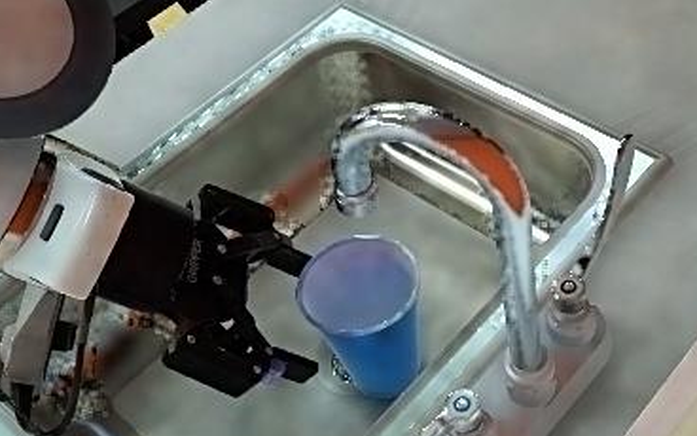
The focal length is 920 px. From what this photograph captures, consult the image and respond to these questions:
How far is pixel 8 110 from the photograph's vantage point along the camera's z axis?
0.46 m

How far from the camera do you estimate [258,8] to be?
907 mm

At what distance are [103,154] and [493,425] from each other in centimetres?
43.4

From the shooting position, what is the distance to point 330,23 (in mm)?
866

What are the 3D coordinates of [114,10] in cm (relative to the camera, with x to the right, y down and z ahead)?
(-22.5, -20.3, 97.0)

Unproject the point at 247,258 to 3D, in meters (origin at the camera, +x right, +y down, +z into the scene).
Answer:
(-0.070, 0.030, 0.675)

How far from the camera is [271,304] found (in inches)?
32.13

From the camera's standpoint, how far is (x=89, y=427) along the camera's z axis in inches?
30.06

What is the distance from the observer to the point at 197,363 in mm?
593

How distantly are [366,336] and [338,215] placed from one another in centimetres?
24.1

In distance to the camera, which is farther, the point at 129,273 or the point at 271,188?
the point at 271,188

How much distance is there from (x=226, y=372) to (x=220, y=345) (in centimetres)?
4.0

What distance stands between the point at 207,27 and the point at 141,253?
37.2 cm

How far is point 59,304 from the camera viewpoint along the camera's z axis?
64.4 cm

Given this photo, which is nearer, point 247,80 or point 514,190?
point 514,190

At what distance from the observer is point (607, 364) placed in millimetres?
582

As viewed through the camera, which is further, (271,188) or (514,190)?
(271,188)
